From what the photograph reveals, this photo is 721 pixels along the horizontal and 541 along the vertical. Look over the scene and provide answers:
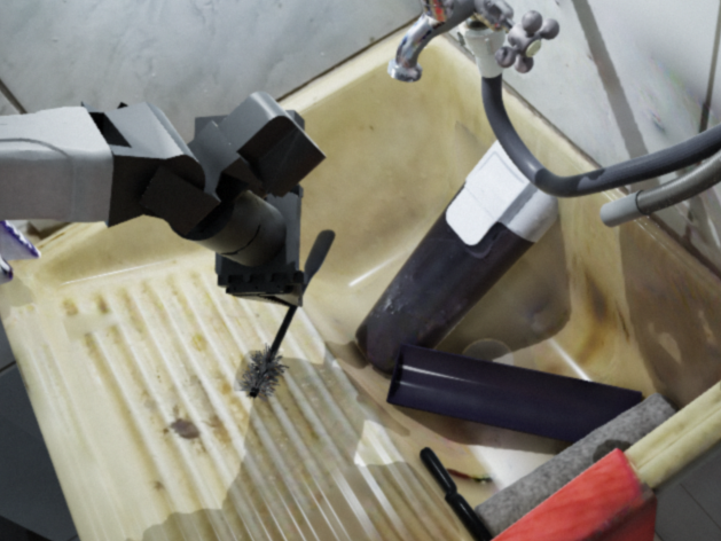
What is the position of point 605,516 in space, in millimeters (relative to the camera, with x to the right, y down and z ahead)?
(186, 187, 589)

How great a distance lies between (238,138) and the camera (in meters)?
0.586

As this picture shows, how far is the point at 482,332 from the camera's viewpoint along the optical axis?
103.5 centimetres

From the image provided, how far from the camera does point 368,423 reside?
0.828 meters

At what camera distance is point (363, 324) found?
3.297 ft

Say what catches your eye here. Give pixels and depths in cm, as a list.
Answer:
- black handled cleaning brush (269, 358): 71.7 cm
- dark water tank (436, 284): 93.4 cm
- valve handle (523, 48): 58.9 cm
- silver faucet tap (459, 6): 60.3 cm
- dark gray hose (608, 177): 58.8 cm

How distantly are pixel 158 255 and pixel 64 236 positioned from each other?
0.347ft

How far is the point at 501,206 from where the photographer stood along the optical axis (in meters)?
0.875

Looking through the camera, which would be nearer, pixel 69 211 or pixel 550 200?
pixel 69 211

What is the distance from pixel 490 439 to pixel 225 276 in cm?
41.5

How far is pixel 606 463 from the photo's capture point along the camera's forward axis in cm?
61.4

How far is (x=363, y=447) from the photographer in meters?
0.806

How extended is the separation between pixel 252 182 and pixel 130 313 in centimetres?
38.3

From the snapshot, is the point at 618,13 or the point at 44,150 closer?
the point at 44,150

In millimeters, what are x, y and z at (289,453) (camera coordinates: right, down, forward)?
(-70, 182, 795)

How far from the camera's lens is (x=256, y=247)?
657 millimetres

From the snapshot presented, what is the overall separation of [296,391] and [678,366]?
40.1 centimetres

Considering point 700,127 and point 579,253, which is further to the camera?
point 579,253
